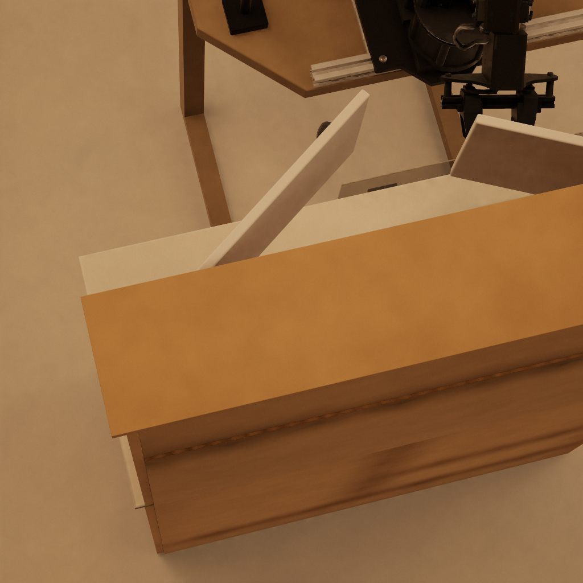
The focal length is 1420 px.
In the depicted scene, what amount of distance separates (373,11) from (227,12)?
16.3cm

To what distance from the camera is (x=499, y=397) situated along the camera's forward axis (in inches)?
53.23

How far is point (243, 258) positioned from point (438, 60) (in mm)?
445

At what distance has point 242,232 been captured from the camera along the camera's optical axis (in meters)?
1.127

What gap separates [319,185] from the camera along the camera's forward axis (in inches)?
49.73

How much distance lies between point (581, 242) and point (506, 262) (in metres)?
0.064

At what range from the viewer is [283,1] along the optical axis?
5.276 feet

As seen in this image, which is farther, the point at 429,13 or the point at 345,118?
the point at 429,13

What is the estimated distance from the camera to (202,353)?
3.563ft

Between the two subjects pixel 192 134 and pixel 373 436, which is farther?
pixel 192 134

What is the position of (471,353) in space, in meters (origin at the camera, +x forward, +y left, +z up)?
(1.110, -0.140, -0.048)

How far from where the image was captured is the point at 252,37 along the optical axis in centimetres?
159.3

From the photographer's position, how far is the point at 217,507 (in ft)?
5.337

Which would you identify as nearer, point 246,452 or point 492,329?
point 492,329

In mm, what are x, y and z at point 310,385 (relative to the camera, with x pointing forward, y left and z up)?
(1085, -14, -72)

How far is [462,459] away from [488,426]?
10.17 inches

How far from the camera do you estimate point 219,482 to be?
4.692 feet
